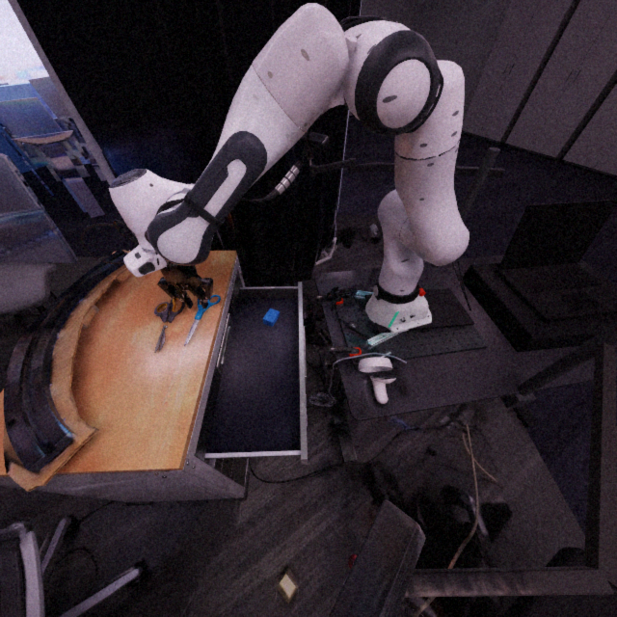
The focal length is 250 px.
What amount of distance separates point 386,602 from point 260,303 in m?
0.921

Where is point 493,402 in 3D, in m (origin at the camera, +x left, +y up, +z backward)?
(-1.094, -0.557, -1.466)

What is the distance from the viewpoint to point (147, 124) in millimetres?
960

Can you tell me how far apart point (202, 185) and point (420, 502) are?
1.501m

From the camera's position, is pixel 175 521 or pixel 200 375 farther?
pixel 175 521

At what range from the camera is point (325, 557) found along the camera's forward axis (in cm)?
102.6

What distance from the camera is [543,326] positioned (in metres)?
0.782

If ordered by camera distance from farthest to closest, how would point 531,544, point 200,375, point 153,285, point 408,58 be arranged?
point 531,544, point 153,285, point 200,375, point 408,58

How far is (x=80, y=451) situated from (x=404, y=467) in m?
1.304

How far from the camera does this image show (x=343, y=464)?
1.246 m

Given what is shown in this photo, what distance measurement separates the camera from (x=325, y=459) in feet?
4.130

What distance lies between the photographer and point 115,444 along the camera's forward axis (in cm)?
50.6

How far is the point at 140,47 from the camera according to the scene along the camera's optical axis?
2.719 ft

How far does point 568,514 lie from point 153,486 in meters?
1.733

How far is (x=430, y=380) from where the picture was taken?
74.1cm

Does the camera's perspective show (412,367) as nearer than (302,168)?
Yes

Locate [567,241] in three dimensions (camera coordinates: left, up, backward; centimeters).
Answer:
(-94.3, 24.4, -90.1)
